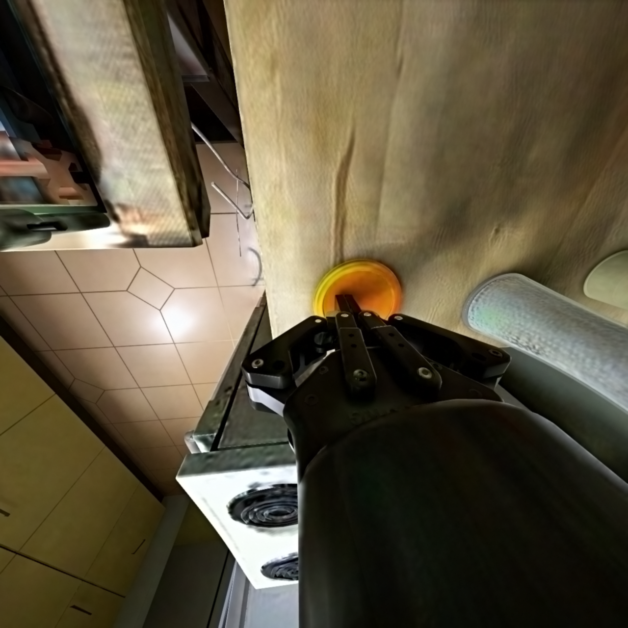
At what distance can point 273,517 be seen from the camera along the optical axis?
0.376m

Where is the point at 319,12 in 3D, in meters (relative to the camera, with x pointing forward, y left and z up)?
(0.101, -0.003, 0.157)

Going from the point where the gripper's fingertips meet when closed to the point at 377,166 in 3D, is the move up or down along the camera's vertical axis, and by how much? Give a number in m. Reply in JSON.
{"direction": "up", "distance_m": 0.094}

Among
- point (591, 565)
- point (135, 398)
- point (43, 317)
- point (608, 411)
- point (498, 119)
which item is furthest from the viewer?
point (135, 398)

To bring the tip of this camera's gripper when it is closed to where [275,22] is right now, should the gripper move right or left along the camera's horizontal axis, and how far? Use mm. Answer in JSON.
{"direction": "left", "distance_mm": 45}

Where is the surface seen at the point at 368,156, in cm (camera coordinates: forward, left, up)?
(13.1, -3.7, 10.6)

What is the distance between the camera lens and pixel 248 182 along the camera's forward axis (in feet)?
2.853

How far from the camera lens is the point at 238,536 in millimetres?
434

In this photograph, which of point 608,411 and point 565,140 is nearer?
point 565,140

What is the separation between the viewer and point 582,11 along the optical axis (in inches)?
4.24

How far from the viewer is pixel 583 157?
0.140m

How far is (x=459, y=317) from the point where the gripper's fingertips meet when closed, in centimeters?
12.5

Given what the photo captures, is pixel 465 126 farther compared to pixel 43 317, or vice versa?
pixel 43 317

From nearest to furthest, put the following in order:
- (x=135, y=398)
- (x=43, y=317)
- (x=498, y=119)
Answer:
1. (x=498, y=119)
2. (x=43, y=317)
3. (x=135, y=398)

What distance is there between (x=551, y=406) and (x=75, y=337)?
2078 millimetres

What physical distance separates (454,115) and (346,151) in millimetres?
71

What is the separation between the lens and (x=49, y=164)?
0.136 m

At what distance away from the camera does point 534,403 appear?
1.489ft

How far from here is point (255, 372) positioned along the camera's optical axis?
82 millimetres

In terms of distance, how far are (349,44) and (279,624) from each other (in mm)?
1425

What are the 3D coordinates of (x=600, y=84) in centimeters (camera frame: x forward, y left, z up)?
(12.2, -18.1, 14.4)

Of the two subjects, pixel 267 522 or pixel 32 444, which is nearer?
pixel 267 522

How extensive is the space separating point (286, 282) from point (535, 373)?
2.044ft

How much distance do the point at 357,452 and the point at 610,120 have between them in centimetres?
26.5

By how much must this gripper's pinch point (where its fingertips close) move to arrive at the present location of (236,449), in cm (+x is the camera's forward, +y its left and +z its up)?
(15.0, 15.4, -23.3)

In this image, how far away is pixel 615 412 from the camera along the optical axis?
13.10 inches

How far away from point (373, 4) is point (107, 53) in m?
0.175
